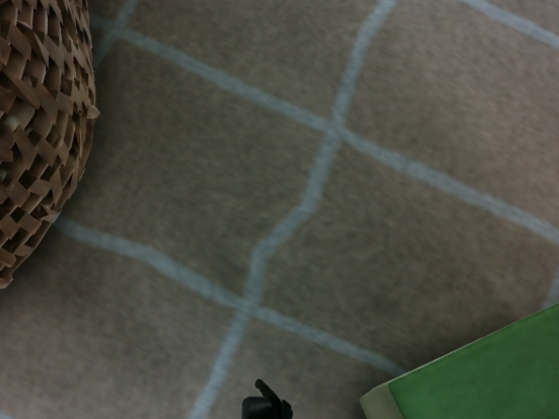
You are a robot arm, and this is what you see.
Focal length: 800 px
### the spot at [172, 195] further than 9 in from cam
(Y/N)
N

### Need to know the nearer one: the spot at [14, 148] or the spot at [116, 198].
The spot at [14, 148]

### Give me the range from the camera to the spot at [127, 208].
6.2 in

